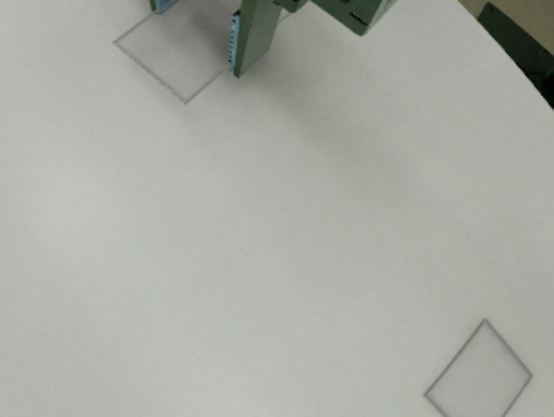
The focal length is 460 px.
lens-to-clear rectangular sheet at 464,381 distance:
20.6 cm
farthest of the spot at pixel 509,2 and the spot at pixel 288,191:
the spot at pixel 509,2
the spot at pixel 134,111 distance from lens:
21.6 cm
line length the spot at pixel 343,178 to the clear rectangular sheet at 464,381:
12.0 cm
